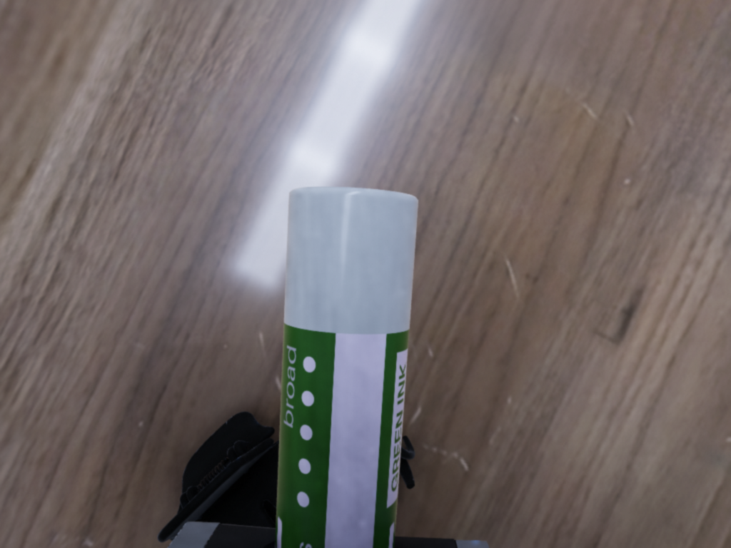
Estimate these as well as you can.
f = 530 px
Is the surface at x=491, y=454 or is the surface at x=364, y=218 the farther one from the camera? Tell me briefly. Looks like the surface at x=491, y=454.
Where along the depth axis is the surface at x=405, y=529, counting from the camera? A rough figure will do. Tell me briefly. The surface at x=405, y=529 sits about 20 cm away.
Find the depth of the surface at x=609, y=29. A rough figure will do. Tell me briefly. 20 cm, roughly.
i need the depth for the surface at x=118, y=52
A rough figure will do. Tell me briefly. The surface at x=118, y=52 sits about 19 cm away.
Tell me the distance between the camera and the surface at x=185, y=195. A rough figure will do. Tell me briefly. 20 cm, roughly.
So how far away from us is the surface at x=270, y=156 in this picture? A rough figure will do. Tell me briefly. About 20 cm.
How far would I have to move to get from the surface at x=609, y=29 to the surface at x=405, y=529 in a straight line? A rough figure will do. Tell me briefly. My estimate is 20 cm.
